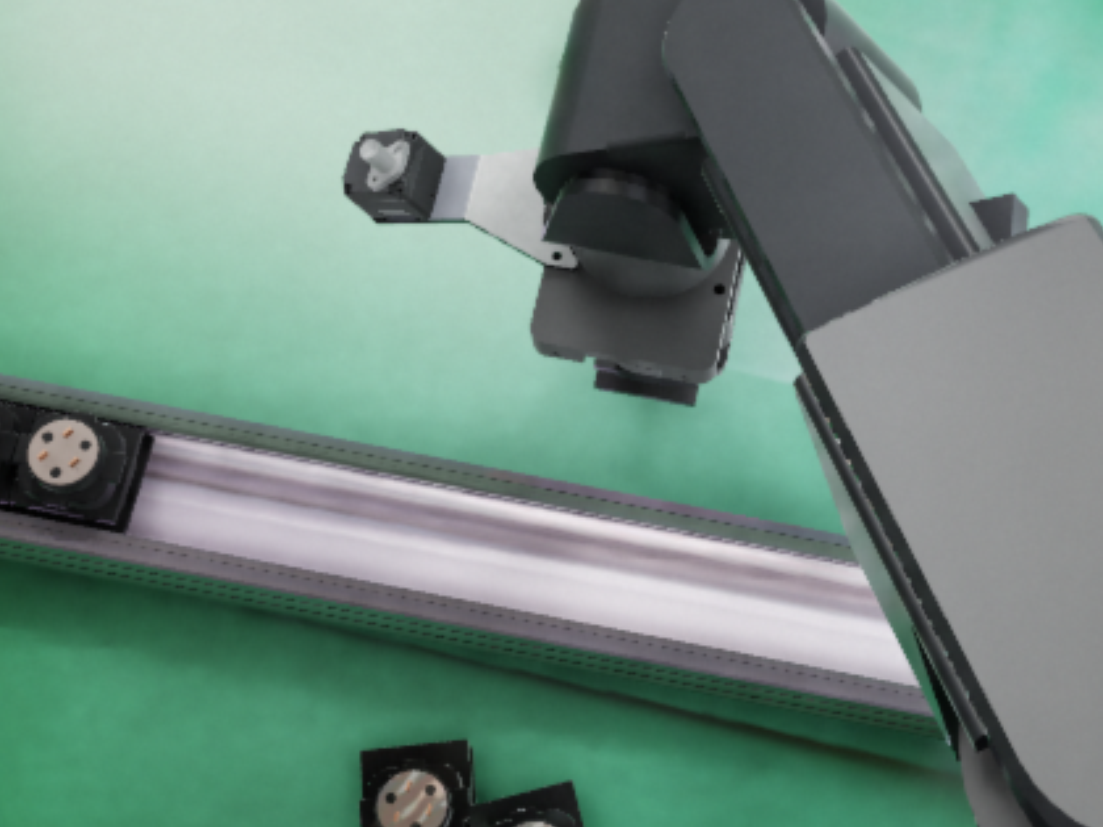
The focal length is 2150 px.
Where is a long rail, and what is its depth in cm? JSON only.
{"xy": [649, 620], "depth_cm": 83.7}
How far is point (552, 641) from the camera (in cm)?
81.8
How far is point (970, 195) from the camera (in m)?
0.60
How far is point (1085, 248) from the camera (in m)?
0.51
